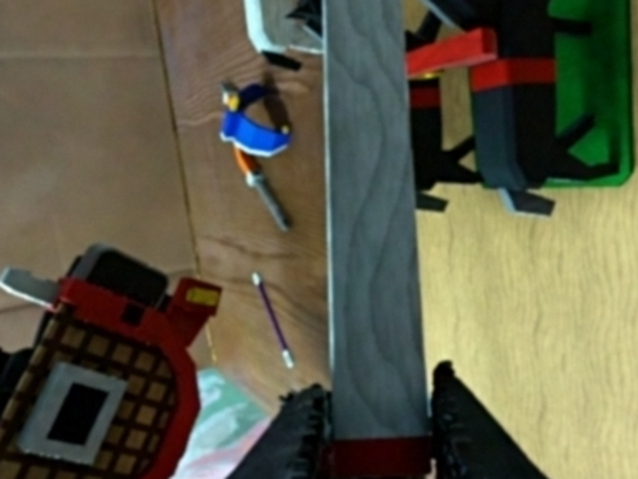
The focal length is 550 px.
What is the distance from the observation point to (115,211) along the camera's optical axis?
1.001 meters

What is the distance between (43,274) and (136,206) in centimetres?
18.5

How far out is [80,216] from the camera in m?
0.979

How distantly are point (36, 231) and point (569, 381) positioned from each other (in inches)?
34.68

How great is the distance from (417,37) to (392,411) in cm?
26.0

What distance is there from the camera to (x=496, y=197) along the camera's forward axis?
0.361 meters

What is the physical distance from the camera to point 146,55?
100.1 cm

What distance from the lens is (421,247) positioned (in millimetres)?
443

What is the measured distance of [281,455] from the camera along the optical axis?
0.071m

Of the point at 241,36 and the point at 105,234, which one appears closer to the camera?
the point at 241,36

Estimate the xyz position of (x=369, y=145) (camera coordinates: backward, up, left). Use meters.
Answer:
(-0.103, 0.018, -0.010)

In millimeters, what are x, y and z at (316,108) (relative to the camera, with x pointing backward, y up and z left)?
(-568, 132, 0)

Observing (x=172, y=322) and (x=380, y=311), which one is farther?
(x=172, y=322)

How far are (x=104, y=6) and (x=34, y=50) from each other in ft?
0.433

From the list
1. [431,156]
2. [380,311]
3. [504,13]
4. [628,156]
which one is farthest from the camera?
[431,156]

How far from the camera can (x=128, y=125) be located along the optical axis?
99.8cm

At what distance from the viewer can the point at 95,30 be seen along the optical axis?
96.4cm

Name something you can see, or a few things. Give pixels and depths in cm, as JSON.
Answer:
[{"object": "long rectangular beam", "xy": [370, 309], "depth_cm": 9.4}, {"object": "red curved toy", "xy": [172, 329], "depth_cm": 21.5}, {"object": "checkered floor panel", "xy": [95, 373], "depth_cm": 19.1}, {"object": "curved toy guard", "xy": [265, 138], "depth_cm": 62.6}]
